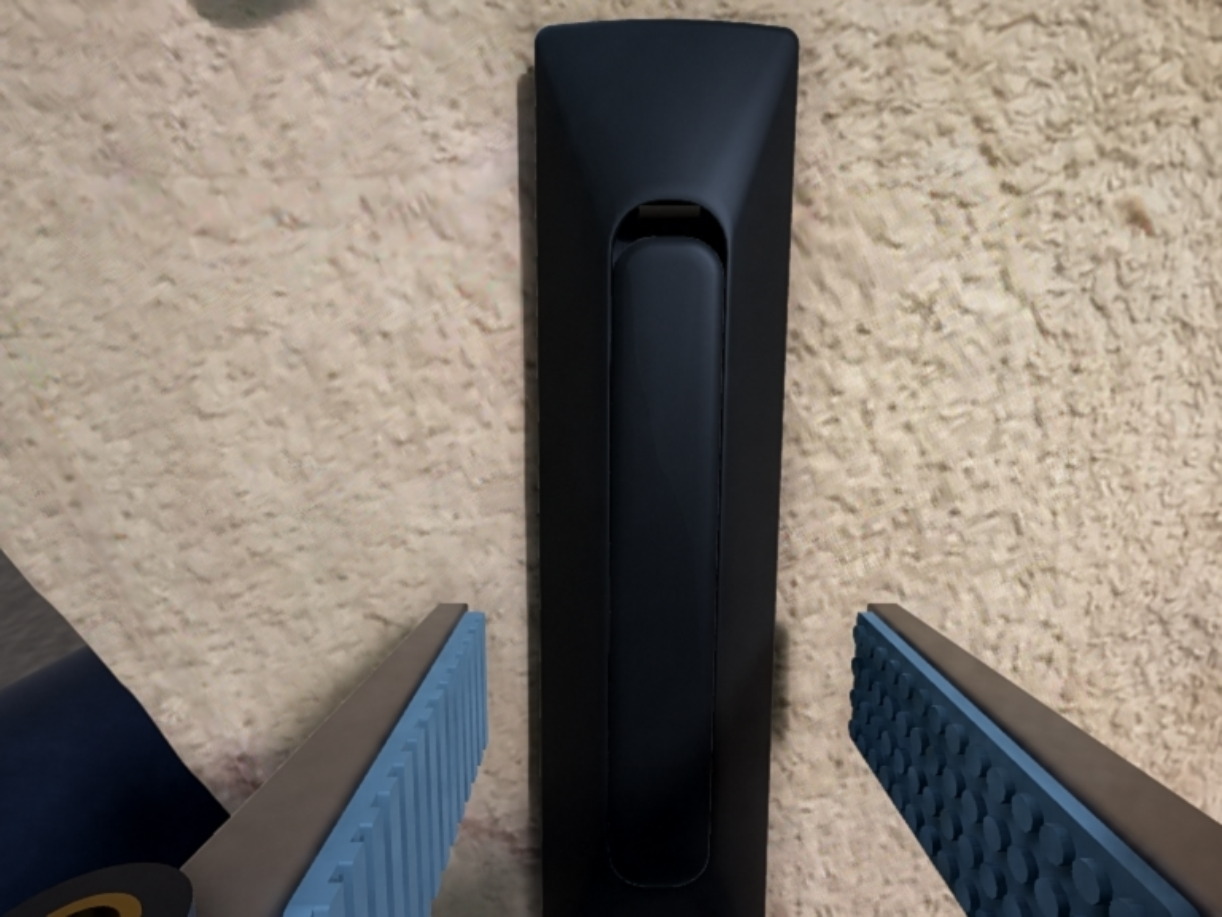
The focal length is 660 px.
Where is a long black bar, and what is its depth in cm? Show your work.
Pixel: (645, 593)
Edges: (664, 886), (668, 205)
Size in the image = √((668 − 664)² + (886 − 205)²) = 681 px
Real size ≈ 11.6 cm
Depth = focal length × real size ÷ size in the image = 660 × 11.6 ÷ 681 = 11.2 cm
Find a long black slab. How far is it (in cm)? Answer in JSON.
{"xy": [739, 105], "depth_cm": 10.5}
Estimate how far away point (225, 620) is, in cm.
12.9
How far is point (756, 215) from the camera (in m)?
0.106
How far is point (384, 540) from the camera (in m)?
0.127
